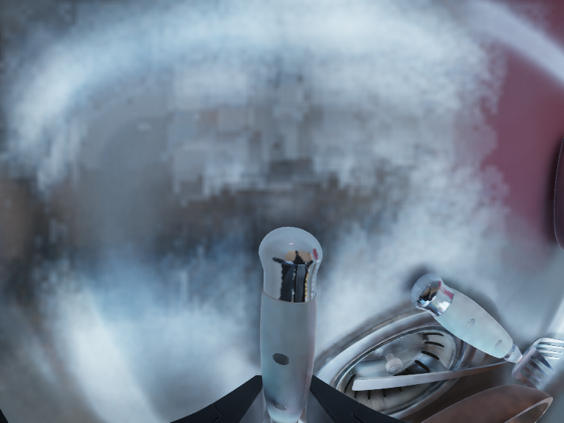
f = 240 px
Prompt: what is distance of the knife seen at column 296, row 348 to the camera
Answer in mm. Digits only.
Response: 57

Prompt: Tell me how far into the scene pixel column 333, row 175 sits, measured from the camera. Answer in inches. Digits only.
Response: 2.7

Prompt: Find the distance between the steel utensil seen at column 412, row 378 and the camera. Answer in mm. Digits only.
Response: 110

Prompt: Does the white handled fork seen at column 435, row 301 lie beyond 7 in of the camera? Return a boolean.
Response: false

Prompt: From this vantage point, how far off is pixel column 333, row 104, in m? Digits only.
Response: 0.062

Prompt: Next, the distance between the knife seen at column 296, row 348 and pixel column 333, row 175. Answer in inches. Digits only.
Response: 1.9

